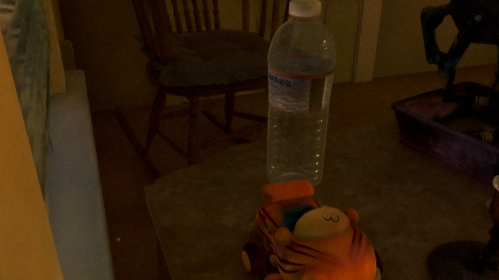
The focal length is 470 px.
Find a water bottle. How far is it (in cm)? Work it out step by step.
Pixel: (311, 45)
Edge pixels: (268, 99), (329, 101)
Size in pixels = sqrt((329 - 268)^2 + (101 - 99)^2) = 61 px
True size: about 6.0 cm
Depth = focal length * true size / size in pixels = 470 * 6.0 / 61 = 46.2 cm
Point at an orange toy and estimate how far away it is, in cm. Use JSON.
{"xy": [338, 263], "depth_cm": 33.9}
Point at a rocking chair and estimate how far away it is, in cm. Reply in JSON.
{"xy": [197, 91], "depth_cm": 128.0}
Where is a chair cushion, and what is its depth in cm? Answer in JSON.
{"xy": [218, 58], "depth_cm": 137.9}
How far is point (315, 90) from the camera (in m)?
0.445
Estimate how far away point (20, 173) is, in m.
0.214
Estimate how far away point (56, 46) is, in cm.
81.2
